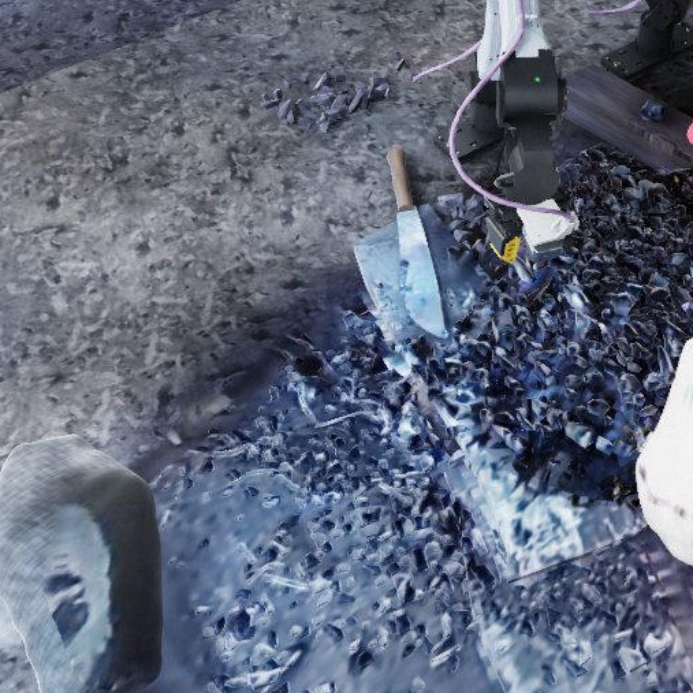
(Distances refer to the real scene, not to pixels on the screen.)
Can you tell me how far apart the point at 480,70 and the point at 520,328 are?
0.442 meters

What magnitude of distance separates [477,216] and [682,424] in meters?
0.533

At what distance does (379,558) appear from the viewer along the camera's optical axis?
1419 millimetres

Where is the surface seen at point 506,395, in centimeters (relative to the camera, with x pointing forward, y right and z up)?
(153.8, 21.1, -6.5)

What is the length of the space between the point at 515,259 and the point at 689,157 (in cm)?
36.9

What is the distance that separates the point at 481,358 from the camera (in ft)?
5.213

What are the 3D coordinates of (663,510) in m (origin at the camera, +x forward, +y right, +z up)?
(1.381, 0.377, -0.195)

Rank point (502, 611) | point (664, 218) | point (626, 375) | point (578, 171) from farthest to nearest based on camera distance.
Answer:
point (578, 171)
point (664, 218)
point (626, 375)
point (502, 611)

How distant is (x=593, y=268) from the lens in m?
1.587

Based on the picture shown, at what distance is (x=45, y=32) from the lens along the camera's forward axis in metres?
2.213

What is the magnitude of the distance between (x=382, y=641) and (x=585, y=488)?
0.314 meters

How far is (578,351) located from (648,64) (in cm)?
76.0

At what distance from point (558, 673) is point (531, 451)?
0.286 metres

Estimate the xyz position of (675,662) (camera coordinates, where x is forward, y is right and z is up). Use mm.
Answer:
(1306, 370, -354)

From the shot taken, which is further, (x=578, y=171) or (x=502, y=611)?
(x=578, y=171)

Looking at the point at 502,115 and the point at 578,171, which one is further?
the point at 578,171

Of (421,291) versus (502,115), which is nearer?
(502,115)

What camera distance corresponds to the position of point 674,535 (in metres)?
1.364

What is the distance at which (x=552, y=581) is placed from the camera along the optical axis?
1.379 meters

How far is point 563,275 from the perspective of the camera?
157.8 centimetres

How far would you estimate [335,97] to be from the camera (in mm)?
2007

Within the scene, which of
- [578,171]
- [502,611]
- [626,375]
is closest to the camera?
[502,611]

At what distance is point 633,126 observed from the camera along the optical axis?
6.051 feet
